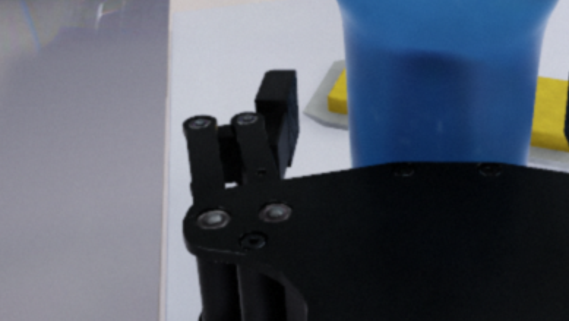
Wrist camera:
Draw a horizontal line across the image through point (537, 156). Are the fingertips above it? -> yes
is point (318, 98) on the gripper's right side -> no
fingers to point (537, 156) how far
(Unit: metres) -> 0.141 metres
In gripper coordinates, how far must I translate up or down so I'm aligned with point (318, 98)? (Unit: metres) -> down 0.070 metres
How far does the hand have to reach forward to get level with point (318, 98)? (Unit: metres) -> 0.148 metres
